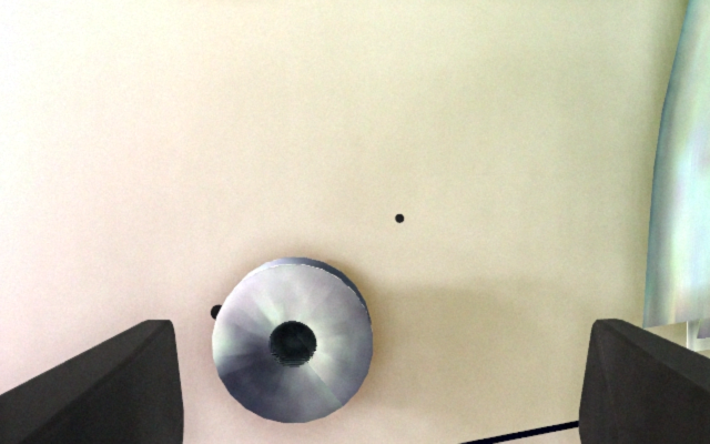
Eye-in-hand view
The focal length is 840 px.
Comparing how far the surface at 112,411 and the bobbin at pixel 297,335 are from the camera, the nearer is the surface at 112,411.
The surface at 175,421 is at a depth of 9 centimeters.
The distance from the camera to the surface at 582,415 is 9 centimeters.
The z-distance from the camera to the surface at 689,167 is 11 centimeters.
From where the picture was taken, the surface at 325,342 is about 11 centimeters away.
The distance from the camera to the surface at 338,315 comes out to 11 centimeters.
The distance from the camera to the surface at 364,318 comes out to 11 centimeters.
